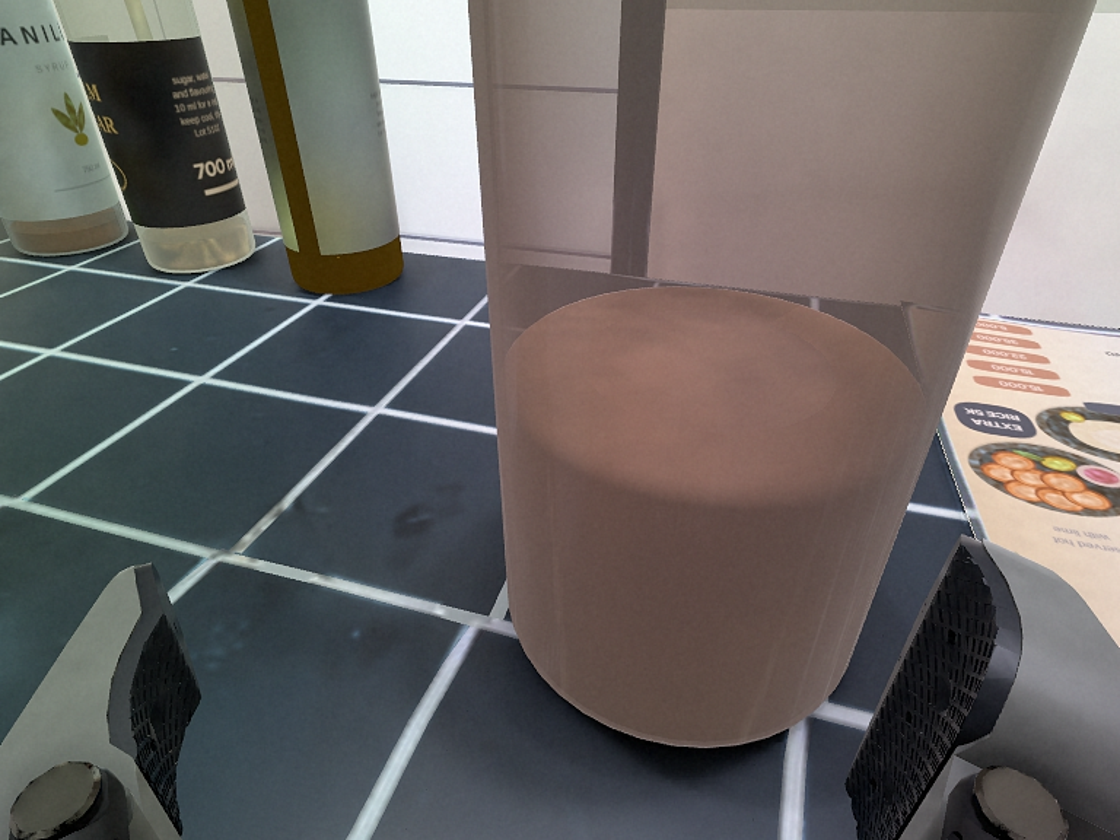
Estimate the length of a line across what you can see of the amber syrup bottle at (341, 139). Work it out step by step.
Physical size ≈ 7.1 cm
Opposite edges: (262, 150), (386, 133)
Apparent size = √((386 - 262)² + (150 - 133)²) = 125 px
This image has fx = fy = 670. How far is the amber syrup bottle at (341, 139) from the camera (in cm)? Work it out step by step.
Depth = focal length · physical size / apparent size = 670 · 7.1 / 125 = 38.1 cm
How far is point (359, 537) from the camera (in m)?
0.24
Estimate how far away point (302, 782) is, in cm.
17.1
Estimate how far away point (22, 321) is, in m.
0.40
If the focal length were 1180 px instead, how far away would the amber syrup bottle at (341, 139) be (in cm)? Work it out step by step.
Depth = focal length · physical size / apparent size = 1180 · 7.1 / 125 = 67.0 cm
